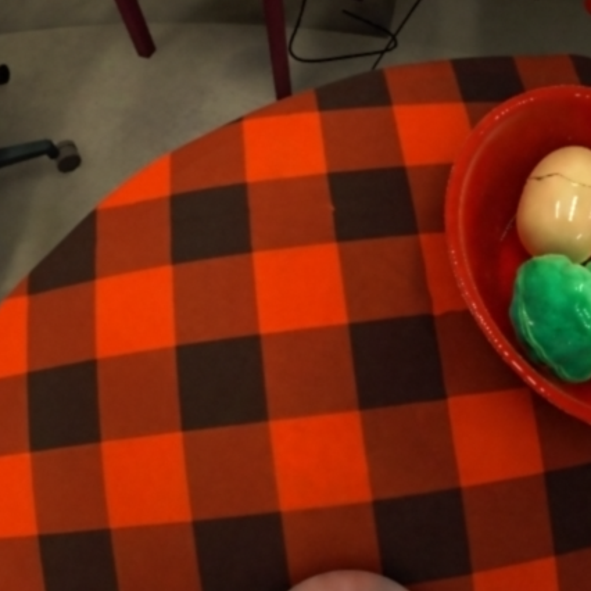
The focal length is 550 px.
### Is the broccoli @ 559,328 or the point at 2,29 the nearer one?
the broccoli @ 559,328

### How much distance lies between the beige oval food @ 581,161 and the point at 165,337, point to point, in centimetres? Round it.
approx. 21 cm

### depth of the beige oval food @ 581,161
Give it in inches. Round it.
approx. 9 in

